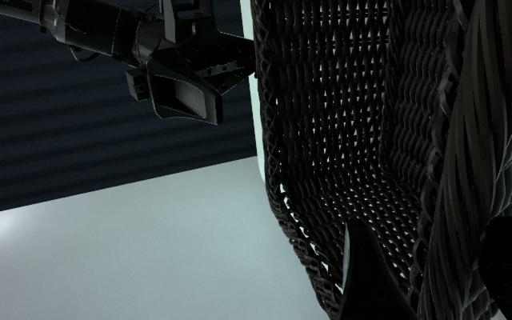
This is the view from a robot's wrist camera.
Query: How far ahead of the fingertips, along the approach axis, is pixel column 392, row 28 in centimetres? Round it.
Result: 15 cm
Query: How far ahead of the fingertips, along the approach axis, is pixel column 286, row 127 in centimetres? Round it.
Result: 16 cm
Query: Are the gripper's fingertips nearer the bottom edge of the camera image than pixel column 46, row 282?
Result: no
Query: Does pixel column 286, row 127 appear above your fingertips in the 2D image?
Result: yes
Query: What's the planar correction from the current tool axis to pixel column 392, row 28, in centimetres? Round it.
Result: right 3 cm, up 6 cm
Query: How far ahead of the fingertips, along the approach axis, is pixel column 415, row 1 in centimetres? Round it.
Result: 14 cm
